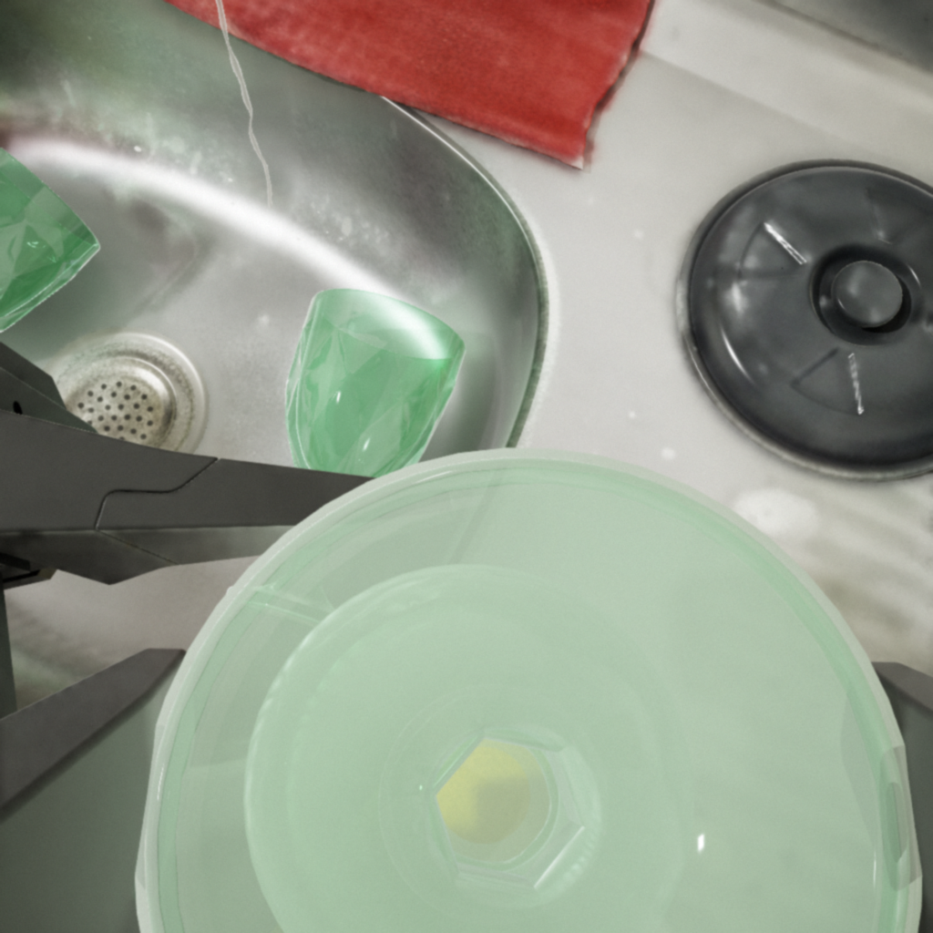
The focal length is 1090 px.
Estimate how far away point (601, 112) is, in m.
0.482
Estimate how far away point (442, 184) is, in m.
0.498
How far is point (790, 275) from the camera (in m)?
0.442
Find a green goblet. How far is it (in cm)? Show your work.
Location: (336, 401)
Edges: (290, 366), (443, 413)
Apparent span = √((443 − 290)² + (413 − 366)²) = 160 px
Real span ≈ 7.7 cm
Depth = focal length × real span ÷ apparent span = 1090 × 7.7 ÷ 160 = 52.5 cm
